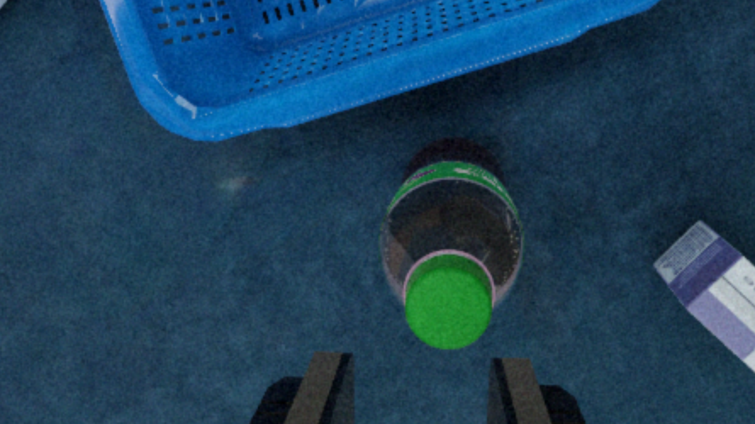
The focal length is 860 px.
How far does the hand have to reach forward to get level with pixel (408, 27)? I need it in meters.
About 0.320 meters
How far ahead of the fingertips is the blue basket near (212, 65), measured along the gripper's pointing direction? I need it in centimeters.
About 32.5 centimeters
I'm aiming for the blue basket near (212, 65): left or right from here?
Left
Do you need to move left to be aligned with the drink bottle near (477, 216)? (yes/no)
No
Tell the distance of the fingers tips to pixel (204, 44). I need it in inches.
About 13.8 inches
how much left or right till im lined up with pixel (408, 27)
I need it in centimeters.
1.3 centimeters to the left
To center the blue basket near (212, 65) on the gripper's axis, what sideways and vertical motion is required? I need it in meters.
0.115 meters to the left, 0.044 meters up
